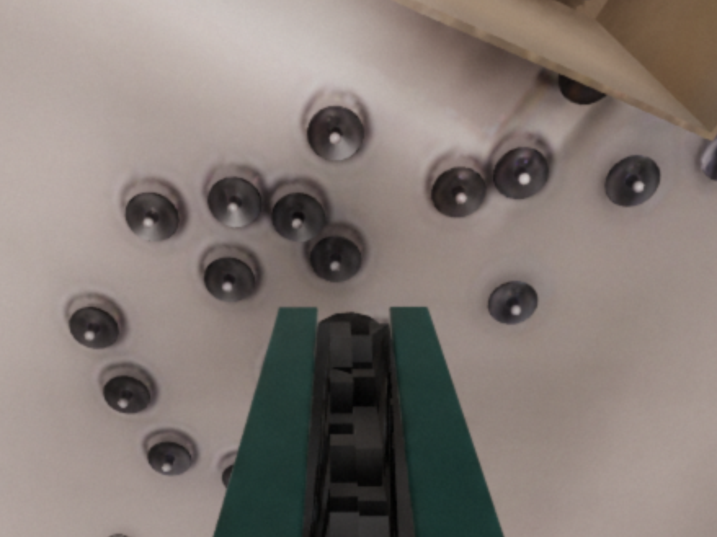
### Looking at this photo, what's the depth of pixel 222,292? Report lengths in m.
Around 0.167 meters.

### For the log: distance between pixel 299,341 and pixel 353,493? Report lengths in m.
Around 0.019 meters.

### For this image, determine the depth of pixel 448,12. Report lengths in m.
Around 0.094 meters.

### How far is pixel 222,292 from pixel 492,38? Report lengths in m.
Around 0.096 meters.

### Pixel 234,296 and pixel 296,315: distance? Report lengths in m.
Around 0.100 meters.

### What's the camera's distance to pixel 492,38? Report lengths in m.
Around 0.094 meters.

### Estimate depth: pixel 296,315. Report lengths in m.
Around 0.071 meters.

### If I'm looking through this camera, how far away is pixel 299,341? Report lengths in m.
Around 0.066 meters.

